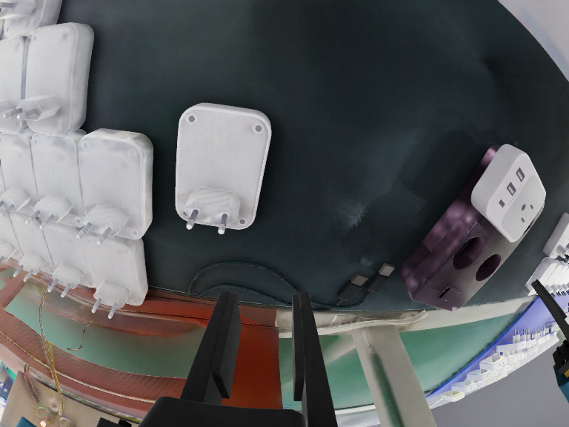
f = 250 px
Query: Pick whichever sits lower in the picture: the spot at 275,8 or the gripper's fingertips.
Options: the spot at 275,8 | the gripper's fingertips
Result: the gripper's fingertips
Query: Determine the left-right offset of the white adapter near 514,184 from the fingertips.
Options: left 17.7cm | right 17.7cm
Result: right 17.7cm
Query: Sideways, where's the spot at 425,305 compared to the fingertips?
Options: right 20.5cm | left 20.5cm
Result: right 20.5cm
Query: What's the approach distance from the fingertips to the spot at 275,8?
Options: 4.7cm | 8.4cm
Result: 8.4cm
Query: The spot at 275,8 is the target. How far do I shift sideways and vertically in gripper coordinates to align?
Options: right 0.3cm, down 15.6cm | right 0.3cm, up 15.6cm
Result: right 0.3cm, up 15.6cm
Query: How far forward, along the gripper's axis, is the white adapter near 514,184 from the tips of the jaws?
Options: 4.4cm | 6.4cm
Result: 4.4cm
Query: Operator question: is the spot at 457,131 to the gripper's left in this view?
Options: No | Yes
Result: No
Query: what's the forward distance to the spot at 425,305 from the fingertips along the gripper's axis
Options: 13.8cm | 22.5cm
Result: 13.8cm
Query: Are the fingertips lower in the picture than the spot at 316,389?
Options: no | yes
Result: no
